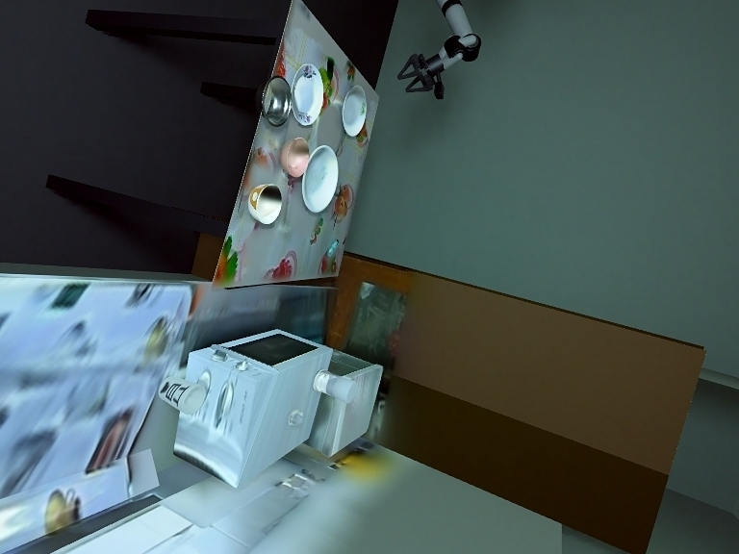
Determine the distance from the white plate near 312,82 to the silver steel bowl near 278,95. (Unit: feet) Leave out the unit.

0.6

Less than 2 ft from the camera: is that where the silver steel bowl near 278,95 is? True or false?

false

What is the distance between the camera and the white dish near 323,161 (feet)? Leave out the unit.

5.0

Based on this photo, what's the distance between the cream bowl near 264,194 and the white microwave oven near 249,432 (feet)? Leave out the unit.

2.0

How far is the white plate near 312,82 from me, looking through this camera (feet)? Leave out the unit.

4.5

